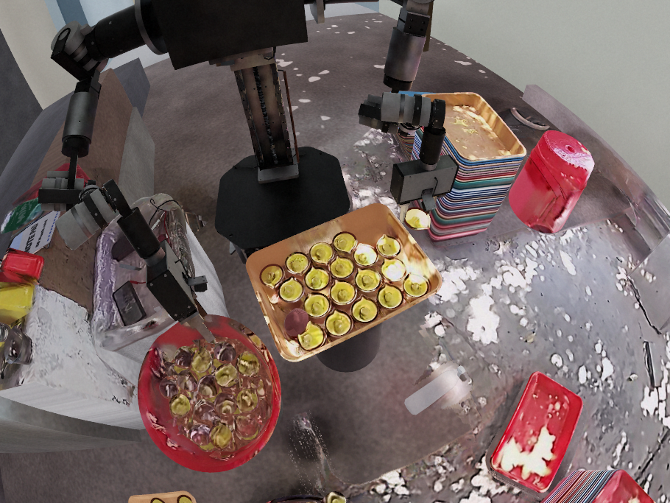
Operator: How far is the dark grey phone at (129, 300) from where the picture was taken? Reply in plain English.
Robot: That's 787 mm.
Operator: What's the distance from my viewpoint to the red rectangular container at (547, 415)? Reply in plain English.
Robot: The depth is 934 mm.
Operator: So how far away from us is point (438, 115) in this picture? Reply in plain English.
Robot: 488 mm or so.
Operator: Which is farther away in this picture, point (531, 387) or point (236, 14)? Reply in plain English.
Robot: Point (531, 387) sits farther back.
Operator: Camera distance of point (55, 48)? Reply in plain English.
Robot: That's 408 mm.
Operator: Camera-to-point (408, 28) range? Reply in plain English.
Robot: I'd say 580 mm.
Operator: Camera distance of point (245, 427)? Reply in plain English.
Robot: 677 mm from the camera.
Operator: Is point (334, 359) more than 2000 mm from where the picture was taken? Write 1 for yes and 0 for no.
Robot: 0
